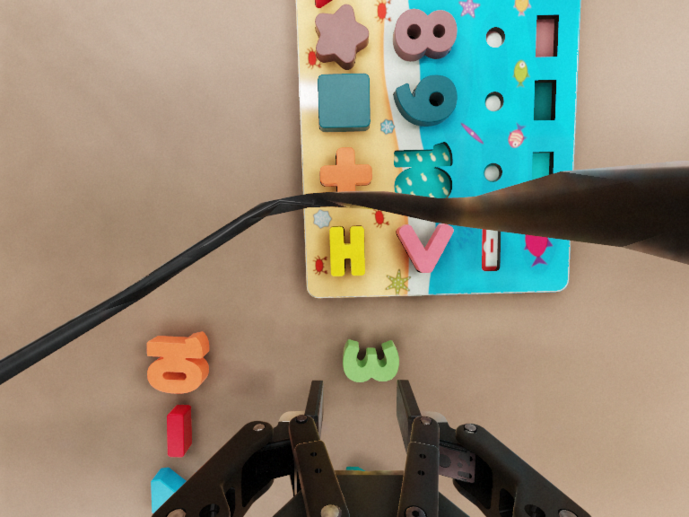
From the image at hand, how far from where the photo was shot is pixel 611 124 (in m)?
0.222

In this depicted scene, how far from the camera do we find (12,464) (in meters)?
0.244

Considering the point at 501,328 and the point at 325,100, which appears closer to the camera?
the point at 325,100

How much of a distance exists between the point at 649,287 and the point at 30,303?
1.428ft

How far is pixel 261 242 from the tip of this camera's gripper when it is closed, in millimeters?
118

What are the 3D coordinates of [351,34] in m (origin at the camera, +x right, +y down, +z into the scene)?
(0.004, -0.135, 0.201)

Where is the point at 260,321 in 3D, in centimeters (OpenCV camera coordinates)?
(-5.9, 4.5, 23.4)

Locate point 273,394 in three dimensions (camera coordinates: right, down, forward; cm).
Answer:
(-5.2, 9.8, 24.0)

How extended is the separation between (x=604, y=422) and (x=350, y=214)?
0.240 meters

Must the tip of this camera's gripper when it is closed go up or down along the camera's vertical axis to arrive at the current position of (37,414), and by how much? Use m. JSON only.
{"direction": "down", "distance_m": 0.030}

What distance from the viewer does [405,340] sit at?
0.775 feet

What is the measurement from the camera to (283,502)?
248 millimetres

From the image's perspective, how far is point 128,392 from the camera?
0.239 meters

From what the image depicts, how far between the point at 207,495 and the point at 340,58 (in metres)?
0.225

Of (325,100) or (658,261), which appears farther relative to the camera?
(658,261)

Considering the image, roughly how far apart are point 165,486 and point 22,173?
236 mm

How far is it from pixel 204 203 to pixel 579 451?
0.325m

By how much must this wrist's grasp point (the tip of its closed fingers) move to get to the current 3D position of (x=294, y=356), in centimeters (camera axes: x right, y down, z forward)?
(-4.5, -1.3, 3.6)

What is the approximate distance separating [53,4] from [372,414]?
347 millimetres

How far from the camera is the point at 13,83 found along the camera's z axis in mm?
217

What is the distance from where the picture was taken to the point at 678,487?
0.249m

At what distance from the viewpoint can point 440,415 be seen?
0.167 m

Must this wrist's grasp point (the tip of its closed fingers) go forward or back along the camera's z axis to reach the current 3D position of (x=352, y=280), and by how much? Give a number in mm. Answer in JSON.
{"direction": "forward", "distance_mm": 23}

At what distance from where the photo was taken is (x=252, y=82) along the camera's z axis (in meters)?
0.218
